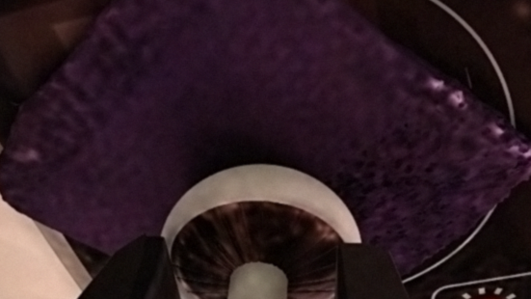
In the end effector's frame, what is the left/right and up/down move toward the purple towel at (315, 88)? Report lengths in mm. Leave out the unit. Count right and down as positive.
=> 13, -30
Which is nearer the fingertip pads, point (415, 17) or point (184, 133)?
=> point (184, 133)
How far forward of the tool tip is the purple towel, along the tool axis? Report lengths in mm. Leave out the unit.
=> 25
